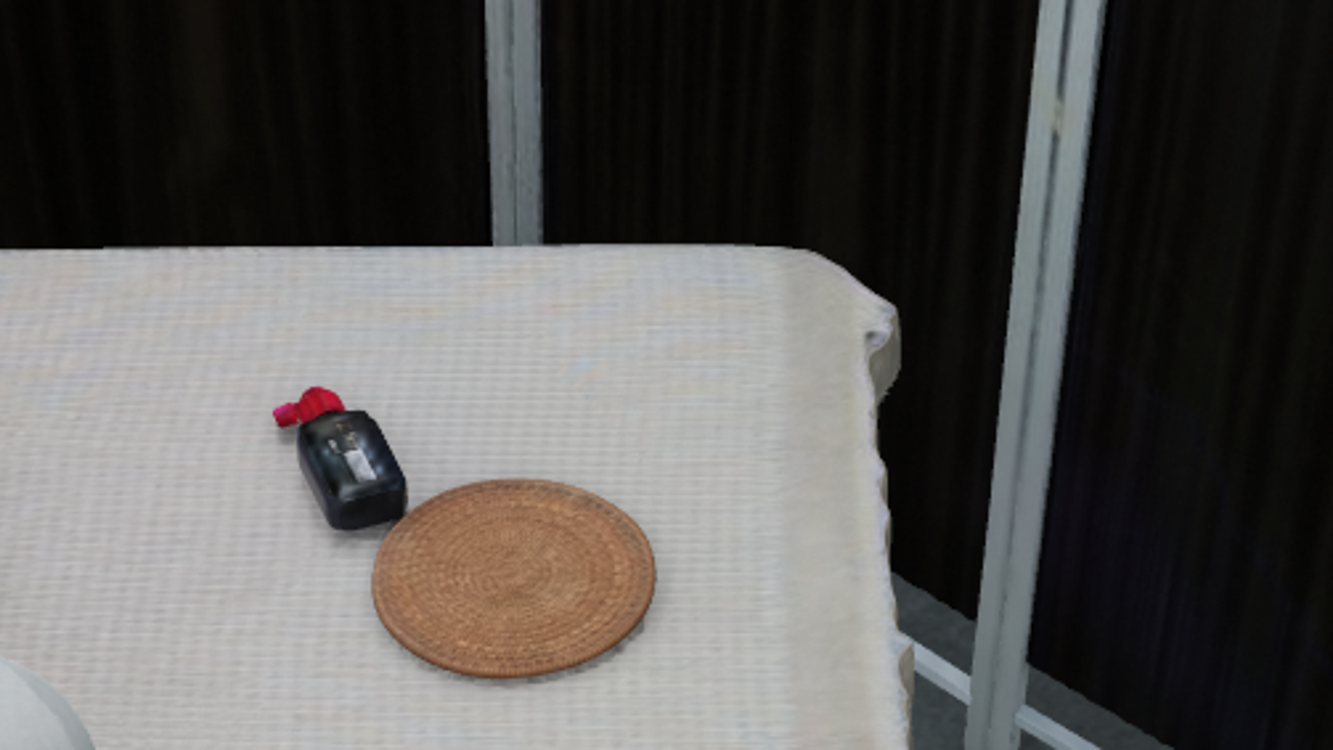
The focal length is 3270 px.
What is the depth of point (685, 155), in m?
2.602
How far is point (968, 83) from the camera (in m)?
2.329
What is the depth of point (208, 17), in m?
2.538
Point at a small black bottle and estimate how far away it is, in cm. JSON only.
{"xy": [345, 459], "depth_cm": 187.7}
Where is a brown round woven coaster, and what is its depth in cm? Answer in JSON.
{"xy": [526, 557], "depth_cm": 185.8}
